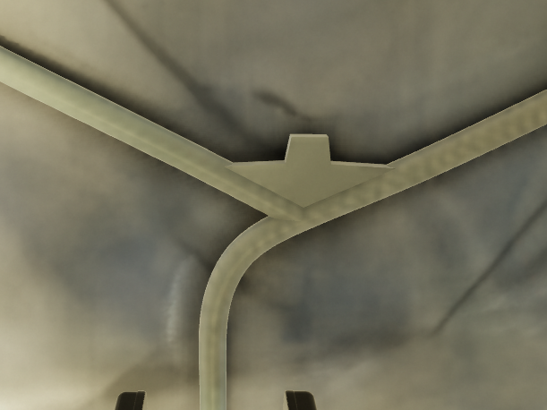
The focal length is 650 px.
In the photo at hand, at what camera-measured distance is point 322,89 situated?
14.6 centimetres

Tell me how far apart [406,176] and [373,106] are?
1.7 cm

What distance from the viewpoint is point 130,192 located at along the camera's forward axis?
0.507 feet

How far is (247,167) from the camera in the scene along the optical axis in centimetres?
14.4

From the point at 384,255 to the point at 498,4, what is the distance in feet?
0.201

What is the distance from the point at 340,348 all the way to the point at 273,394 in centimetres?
2.3

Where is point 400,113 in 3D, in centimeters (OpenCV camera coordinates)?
(2.8, -2.0, 14.8)

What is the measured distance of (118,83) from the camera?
0.143 metres

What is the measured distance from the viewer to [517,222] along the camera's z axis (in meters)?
0.161

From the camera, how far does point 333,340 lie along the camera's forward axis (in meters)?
0.174

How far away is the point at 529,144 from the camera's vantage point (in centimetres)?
15.4

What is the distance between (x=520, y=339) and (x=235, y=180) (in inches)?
3.52

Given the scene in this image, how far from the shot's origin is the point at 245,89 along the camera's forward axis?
0.146 meters

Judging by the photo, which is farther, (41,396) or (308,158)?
(41,396)

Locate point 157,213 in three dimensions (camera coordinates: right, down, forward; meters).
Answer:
(-0.029, 0.002, 0.157)

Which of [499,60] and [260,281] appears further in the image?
[260,281]

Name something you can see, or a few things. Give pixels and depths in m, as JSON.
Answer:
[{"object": "white hanger", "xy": [265, 185], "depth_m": 0.146}]

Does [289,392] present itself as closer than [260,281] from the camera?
Yes
